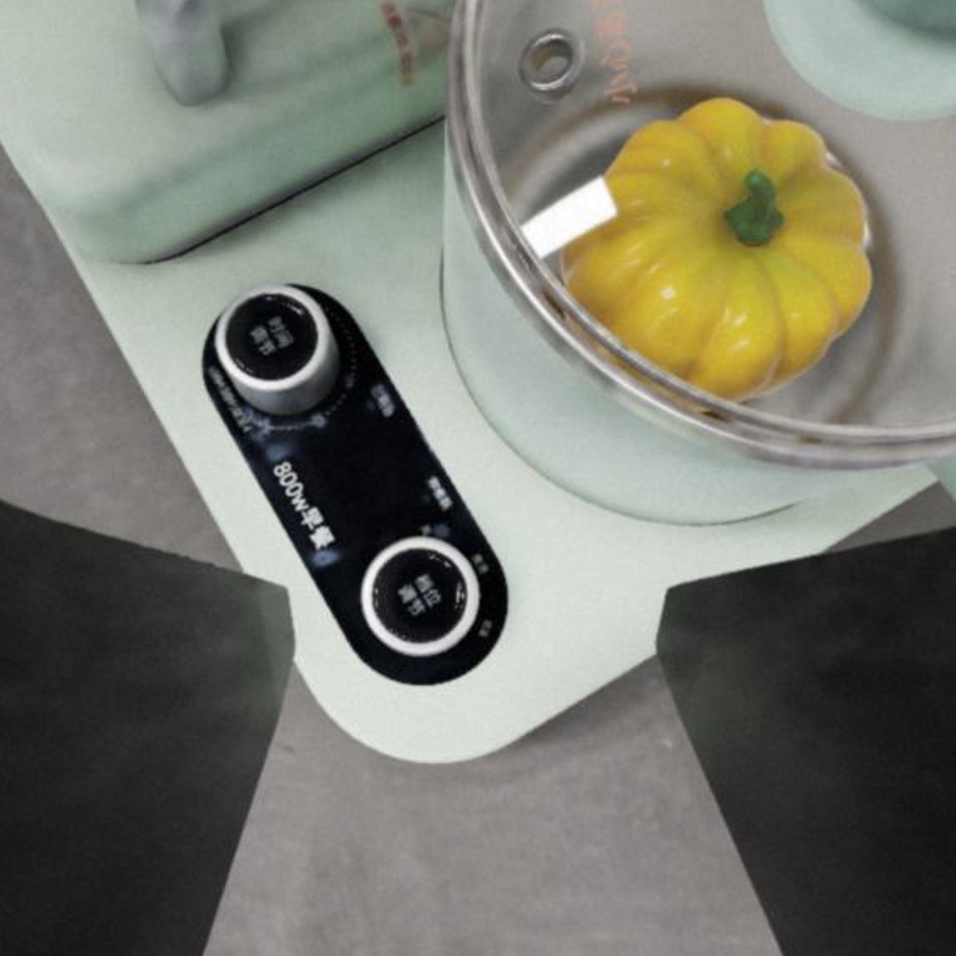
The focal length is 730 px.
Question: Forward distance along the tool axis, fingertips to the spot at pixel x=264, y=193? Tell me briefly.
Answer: Roughly 16.5 centimetres ahead of the tips.

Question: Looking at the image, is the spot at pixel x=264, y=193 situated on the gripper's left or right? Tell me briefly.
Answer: Hmm, left.

